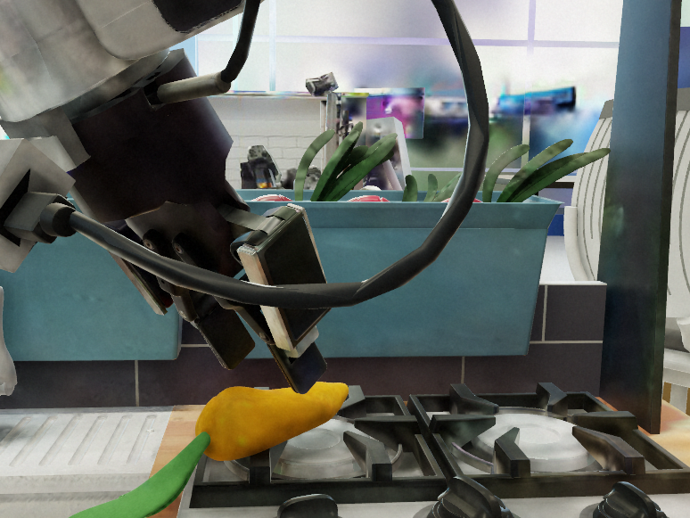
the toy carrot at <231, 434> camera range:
36.2 cm
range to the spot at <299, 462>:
40.4 cm
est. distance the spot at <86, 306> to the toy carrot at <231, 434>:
19.5 cm
